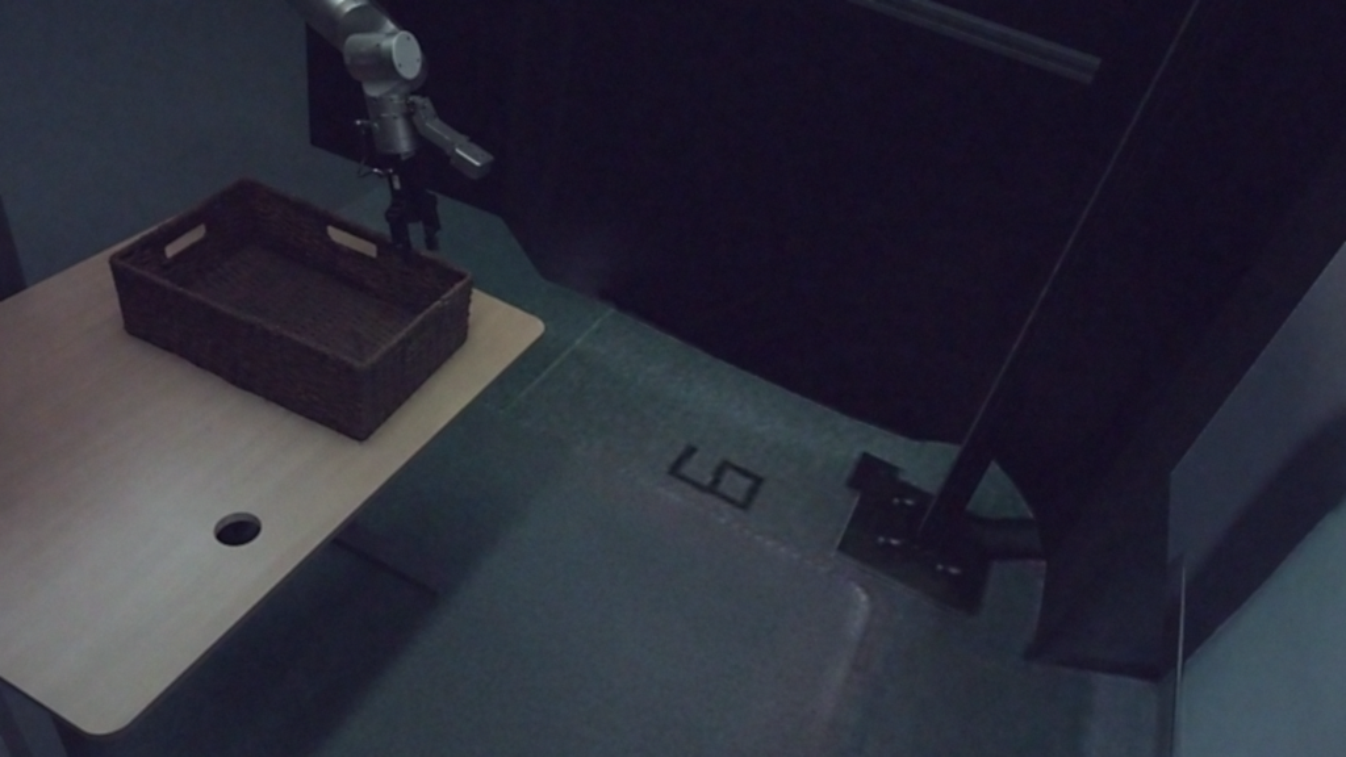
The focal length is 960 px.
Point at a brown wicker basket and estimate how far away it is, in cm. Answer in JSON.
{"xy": [266, 263], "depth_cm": 144.1}
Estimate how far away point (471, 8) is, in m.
2.436
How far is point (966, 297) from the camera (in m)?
2.098
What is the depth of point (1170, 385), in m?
1.791
